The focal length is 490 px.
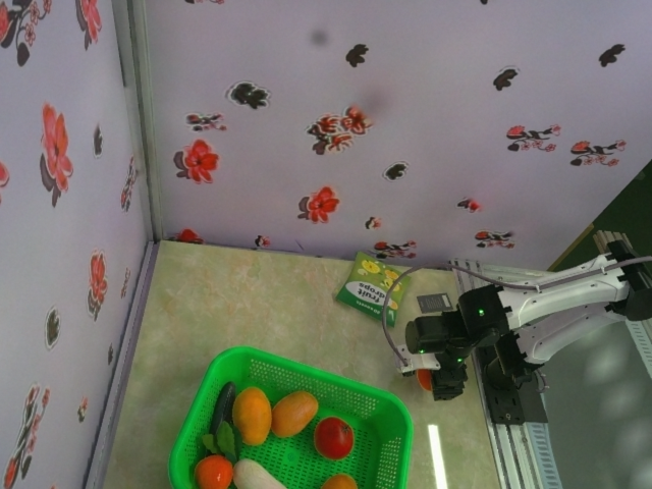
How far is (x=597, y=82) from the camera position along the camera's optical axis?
2.821 ft

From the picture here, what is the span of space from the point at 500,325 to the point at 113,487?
677 millimetres

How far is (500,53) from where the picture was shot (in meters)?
0.812

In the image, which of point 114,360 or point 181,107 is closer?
point 181,107

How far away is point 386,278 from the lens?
3.768 ft

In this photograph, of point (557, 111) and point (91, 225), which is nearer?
point (91, 225)

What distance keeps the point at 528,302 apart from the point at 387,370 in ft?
1.209

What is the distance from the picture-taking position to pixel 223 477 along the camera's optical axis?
31.09 inches

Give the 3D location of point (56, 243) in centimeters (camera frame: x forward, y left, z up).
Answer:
(58.9, 32.5, 0.1)

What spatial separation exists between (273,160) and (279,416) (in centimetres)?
48.8

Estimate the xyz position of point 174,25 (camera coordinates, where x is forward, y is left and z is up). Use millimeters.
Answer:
(761, 235, 340)

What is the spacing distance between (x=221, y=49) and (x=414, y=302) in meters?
0.685

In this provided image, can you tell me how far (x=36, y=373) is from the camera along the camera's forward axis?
570 millimetres

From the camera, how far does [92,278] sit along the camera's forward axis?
2.445 feet

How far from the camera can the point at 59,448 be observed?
0.680m

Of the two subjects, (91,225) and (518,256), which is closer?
(91,225)

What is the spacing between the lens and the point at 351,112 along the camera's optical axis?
89.7 cm
